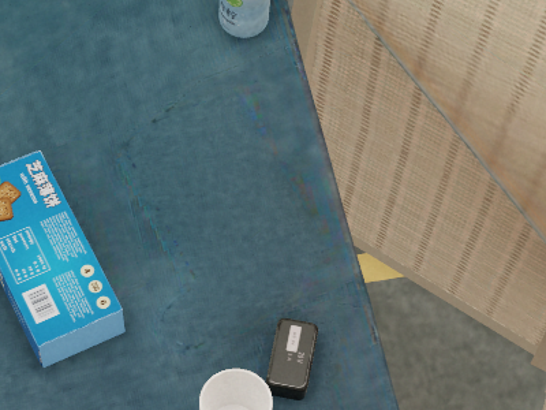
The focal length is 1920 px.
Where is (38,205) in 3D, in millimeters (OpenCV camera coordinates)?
(-249, 1, 2042)

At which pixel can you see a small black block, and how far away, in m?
[285,358], 1.999 m

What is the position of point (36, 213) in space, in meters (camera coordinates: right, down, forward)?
(-0.252, 0.009, 2.038)

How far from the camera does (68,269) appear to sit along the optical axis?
2.01m

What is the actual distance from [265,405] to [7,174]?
0.38 m

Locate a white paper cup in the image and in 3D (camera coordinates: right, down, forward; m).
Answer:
(238, 395), at (-0.036, 0.195, 1.970)

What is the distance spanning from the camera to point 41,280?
78.85 inches

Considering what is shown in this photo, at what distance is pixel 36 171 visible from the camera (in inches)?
81.14

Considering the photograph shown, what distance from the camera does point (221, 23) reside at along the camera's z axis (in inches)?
86.60

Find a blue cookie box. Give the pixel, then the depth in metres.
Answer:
[37,227], 2.030 metres

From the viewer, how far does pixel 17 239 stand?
6.637 ft

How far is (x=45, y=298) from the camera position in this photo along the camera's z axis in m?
1.99

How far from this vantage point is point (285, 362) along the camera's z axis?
2.00 meters

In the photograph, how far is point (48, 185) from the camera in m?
2.05

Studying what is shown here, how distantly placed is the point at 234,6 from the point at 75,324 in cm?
41.3
